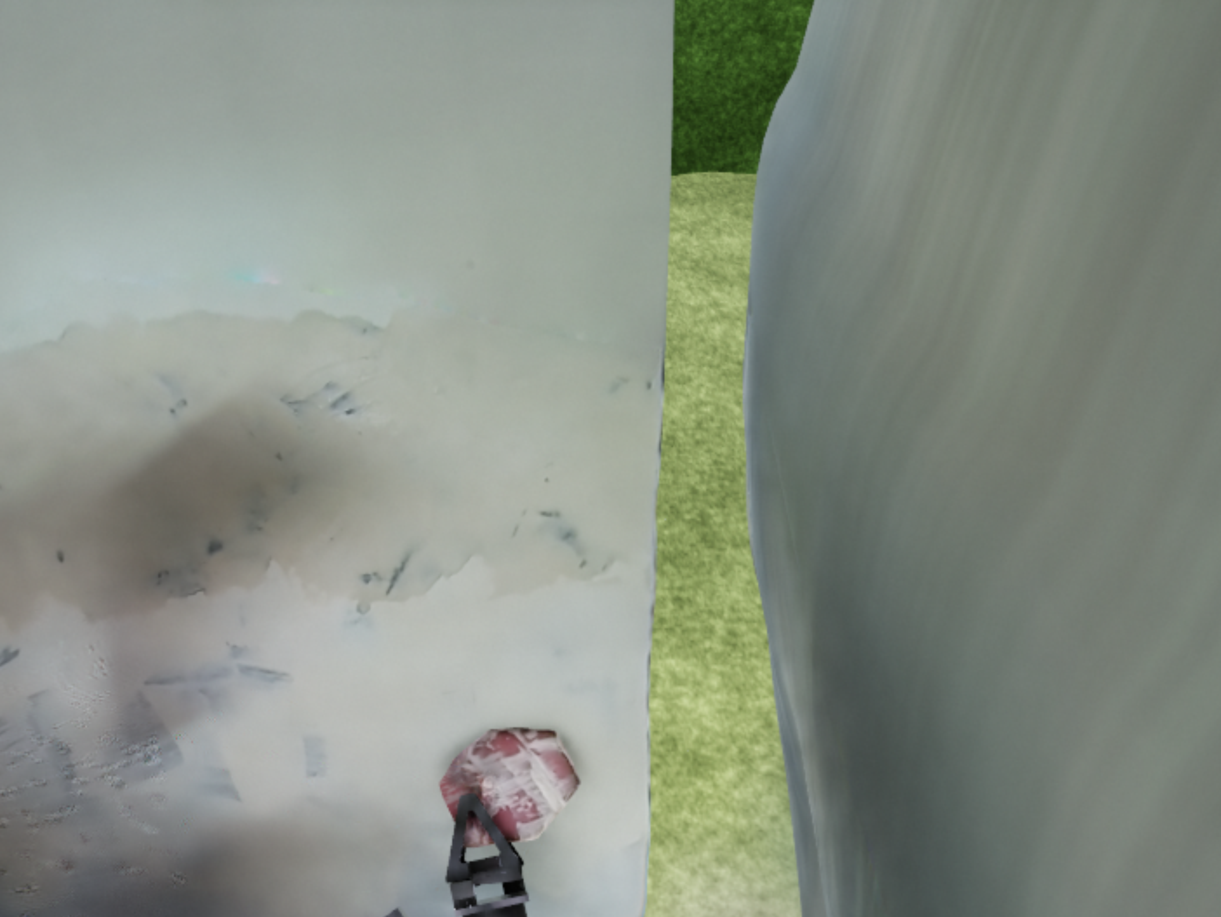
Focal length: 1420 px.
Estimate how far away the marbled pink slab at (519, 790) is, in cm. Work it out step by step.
Actual span ≈ 10.2 cm
Opposite edges: (471, 742), (551, 822)
Span in pixels = √((551 - 471)² + (822 - 742)²) = 113 px
Depth = focal length × actual span / span in pixels = 1420 × 10.2 / 113 = 128.2 cm
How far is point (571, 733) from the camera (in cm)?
130.7
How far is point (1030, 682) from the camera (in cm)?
53.5
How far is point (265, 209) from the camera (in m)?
1.064
